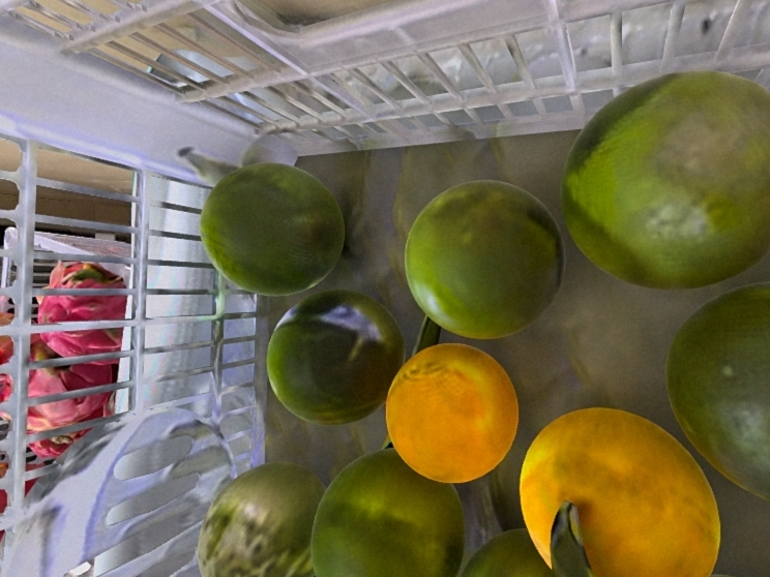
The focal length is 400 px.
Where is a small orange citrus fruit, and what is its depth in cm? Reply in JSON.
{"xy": [463, 391], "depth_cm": 13.6}
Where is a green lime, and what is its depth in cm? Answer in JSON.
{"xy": [515, 250], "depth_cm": 12.1}
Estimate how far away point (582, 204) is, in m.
0.111
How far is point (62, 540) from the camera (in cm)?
15.7
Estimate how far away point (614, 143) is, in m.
0.102
